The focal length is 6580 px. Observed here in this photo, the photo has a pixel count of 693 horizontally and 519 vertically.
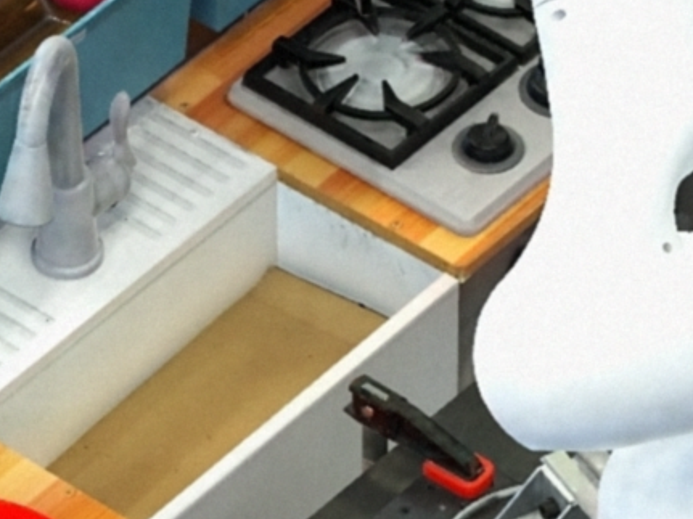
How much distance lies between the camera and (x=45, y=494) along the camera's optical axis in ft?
14.063

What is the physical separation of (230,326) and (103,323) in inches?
5.40

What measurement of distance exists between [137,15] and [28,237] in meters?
0.170

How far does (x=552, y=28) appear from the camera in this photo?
11.820ft

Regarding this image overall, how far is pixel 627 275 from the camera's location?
11.666 feet

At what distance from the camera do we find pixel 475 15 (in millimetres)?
4614

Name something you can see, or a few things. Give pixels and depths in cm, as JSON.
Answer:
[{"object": "grey tap", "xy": [31, 188], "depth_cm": 427.3}]

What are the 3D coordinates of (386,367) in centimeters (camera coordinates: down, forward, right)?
(7.2, 442.8, 2.7)

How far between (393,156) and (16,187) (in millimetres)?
328

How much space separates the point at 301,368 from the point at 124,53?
0.820 feet

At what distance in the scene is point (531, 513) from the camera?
4.061 meters

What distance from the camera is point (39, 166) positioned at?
14.013 feet

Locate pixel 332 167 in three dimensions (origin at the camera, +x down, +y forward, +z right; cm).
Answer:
(-6.3, 451.8, -1.0)

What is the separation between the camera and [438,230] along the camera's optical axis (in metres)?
4.472

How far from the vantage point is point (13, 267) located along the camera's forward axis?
4445 mm
